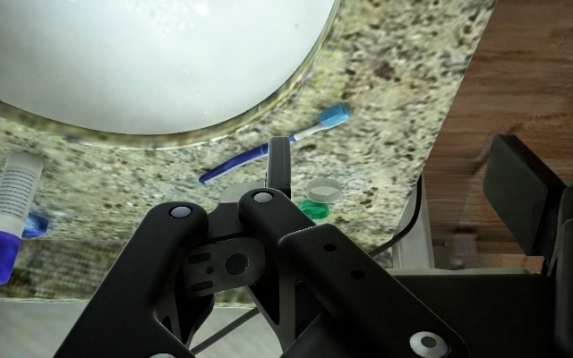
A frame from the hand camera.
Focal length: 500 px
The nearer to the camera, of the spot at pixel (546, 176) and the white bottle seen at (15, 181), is the spot at pixel (546, 176).
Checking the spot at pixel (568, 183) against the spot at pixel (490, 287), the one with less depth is the spot at pixel (490, 287).
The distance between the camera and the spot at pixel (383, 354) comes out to 7.3 cm.
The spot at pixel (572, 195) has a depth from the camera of 11.8 cm.
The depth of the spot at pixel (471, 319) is 8.6 cm.
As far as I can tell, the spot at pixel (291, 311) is 10.2 cm from the camera.
